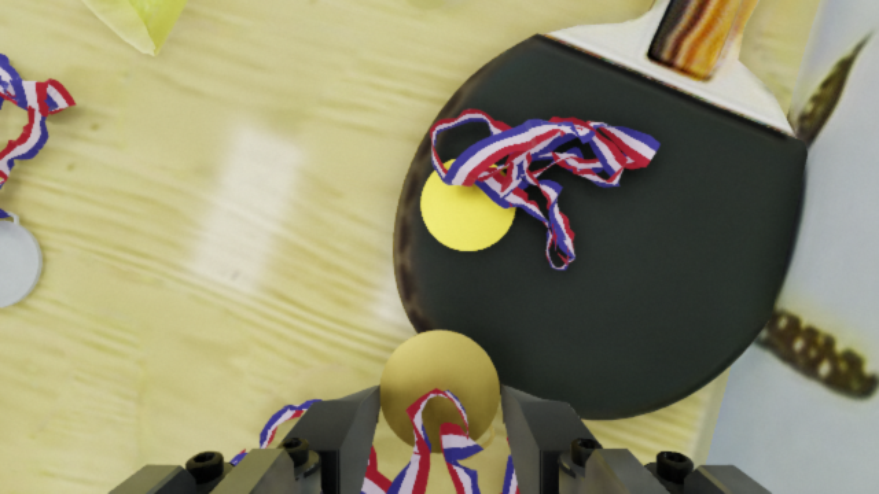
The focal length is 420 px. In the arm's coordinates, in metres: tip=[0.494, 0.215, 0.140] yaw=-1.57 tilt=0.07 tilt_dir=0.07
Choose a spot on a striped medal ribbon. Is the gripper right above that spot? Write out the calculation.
Striped medal ribbon: pixel (44, 92)
Going straight down, the gripper lands at: (440, 361)
Gap right in the image ≈ -0.165 m
Gap up in the image ≈ 0.113 m
Image right, in the arm's axes = (cos(yaw), sin(yaw)) = (cos(-1.57), sin(-1.57)) = (0.001, -1.000)
Image up, in the arm's axes = (-sin(yaw), cos(yaw)) = (1.000, 0.001)
Move = gap right × image right + gap up × image up = -0.165 × (0.001, -1.000) + 0.113 × (1.000, 0.001) = (0.113, 0.165) m
Target = tip + move = (0.494, 0.215) + (0.113, 0.165) = (0.607, 0.380) m
Length of the move = √(0.113² + 0.165²) = 0.200 m
Lined up (within 0.02 m)? 0.200 ≥ 0.02, so no
